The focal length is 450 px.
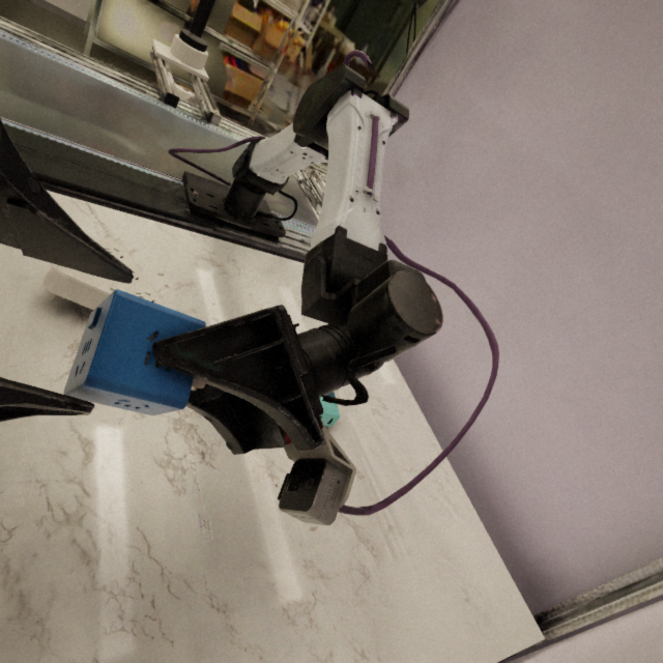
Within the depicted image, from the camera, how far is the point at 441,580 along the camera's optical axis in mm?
544

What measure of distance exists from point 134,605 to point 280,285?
55.2cm

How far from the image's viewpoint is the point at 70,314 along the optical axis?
52.9 cm

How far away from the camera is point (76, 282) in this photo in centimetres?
50.6

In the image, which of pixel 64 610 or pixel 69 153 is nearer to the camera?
pixel 64 610

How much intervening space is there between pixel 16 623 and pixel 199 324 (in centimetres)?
24.9

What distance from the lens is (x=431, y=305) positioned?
363 mm

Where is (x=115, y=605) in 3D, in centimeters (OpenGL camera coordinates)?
(-16.9, -21.4, -35.6)

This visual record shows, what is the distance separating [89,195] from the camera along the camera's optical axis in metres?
0.722

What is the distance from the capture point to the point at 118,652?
0.337 meters

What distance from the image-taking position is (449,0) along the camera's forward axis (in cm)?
97.5

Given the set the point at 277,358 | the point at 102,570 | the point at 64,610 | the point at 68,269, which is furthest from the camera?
the point at 68,269

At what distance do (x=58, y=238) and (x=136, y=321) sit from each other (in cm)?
6.3

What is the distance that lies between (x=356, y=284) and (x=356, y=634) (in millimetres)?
339

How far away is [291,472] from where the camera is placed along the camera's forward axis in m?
0.359

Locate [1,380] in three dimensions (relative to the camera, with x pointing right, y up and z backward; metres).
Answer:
(-0.159, -0.024, -0.219)

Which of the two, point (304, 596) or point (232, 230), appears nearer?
point (304, 596)

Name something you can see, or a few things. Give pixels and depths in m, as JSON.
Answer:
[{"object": "blue cube socket", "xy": [108, 338], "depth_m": 0.257}]
